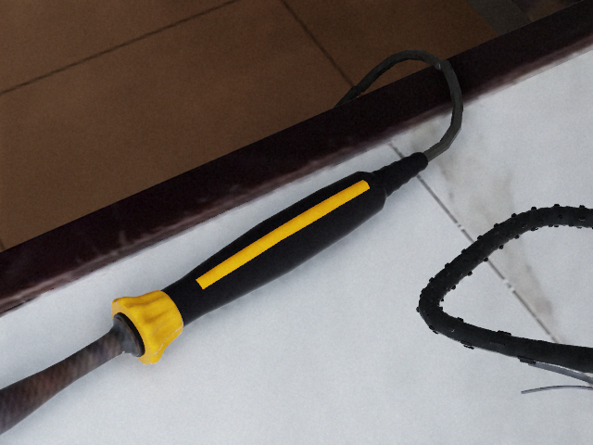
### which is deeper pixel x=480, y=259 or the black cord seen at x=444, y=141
the black cord seen at x=444, y=141

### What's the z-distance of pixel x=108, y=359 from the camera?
around 0.618 meters

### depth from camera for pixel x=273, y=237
around 0.643 meters

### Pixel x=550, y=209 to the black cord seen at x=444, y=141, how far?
around 0.145 meters

